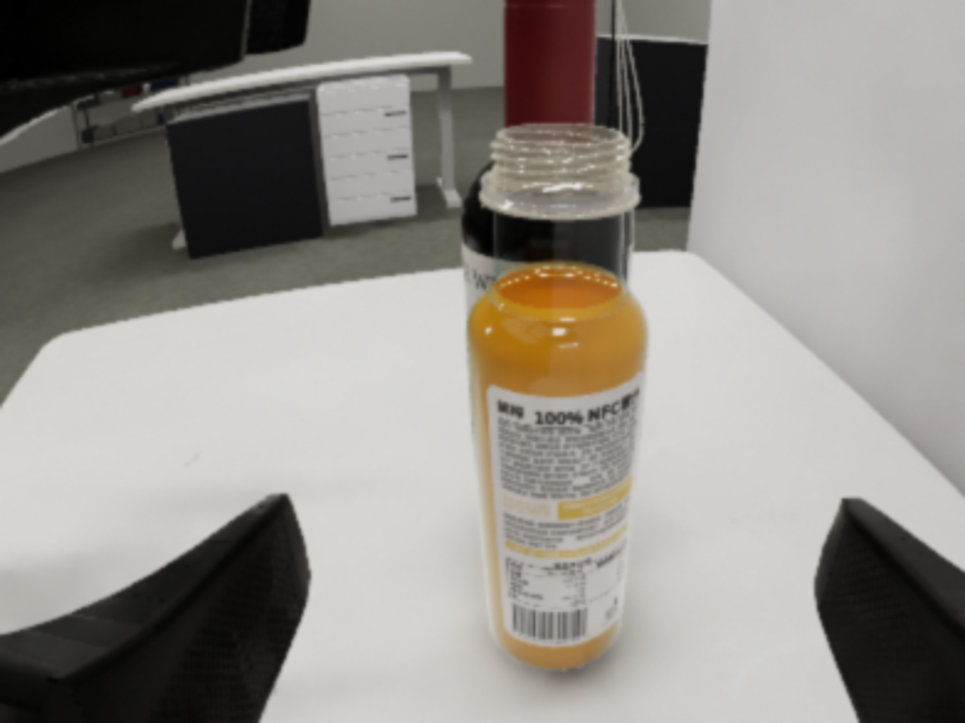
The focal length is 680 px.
I need the width of the orange juice bottle seen at column 559, row 299. Report lengths in centimeters.
4.9 cm
How far apart, point to point, are the dark wine bottle seen at column 531, row 33 and the orange juice bottle seen at column 559, row 299, in centimeters?
About 9.0 cm apart.
